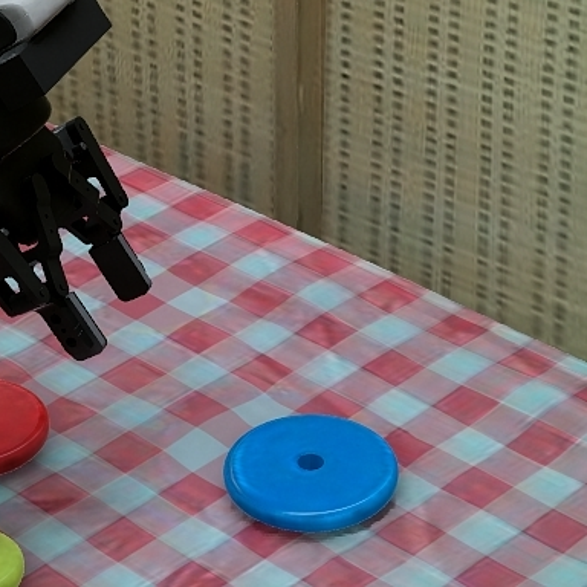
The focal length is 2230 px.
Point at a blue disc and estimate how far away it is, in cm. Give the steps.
Pixel: (338, 470)
Edge pixels: (223, 473), (398, 473)
Apparent size = 398 - 223 = 175 px
Physical size: about 10.8 cm
Depth = focal length * physical size / apparent size = 2230 * 10.8 / 175 = 137.6 cm
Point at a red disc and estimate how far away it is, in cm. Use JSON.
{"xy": [3, 418], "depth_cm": 143.0}
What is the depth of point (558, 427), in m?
1.426
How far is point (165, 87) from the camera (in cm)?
222.0
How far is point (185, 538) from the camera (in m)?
1.348
